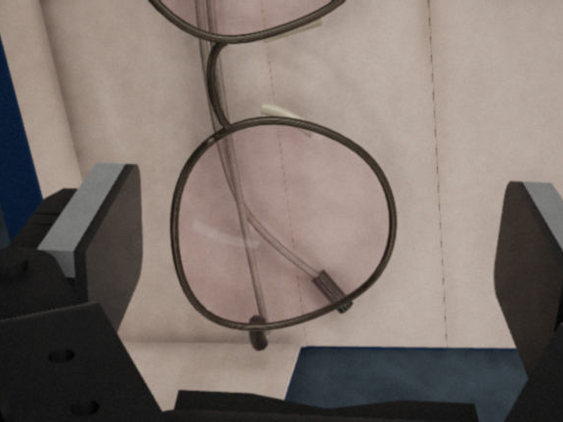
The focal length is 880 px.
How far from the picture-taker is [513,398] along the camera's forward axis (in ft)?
0.764

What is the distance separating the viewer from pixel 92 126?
8.69 inches

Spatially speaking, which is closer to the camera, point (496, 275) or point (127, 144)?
point (496, 275)

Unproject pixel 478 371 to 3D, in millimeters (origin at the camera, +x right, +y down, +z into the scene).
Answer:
(52, 42, 232)

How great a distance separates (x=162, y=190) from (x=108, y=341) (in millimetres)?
138

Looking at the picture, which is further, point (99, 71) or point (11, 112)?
point (99, 71)

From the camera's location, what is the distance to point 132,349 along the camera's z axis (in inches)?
9.65

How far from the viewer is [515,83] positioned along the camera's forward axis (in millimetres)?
194

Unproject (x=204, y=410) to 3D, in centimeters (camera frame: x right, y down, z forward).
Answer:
(-0.8, 2.0, 8.9)

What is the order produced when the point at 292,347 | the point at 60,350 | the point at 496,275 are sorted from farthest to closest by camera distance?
the point at 292,347 → the point at 496,275 → the point at 60,350

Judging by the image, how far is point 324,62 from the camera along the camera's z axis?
201 millimetres

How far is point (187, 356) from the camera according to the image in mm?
239

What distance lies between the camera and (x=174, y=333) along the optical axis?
244 millimetres

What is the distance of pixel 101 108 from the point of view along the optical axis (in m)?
0.218

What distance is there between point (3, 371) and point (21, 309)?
21 mm

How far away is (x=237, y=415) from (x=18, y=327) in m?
0.024

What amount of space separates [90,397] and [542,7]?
14.2cm
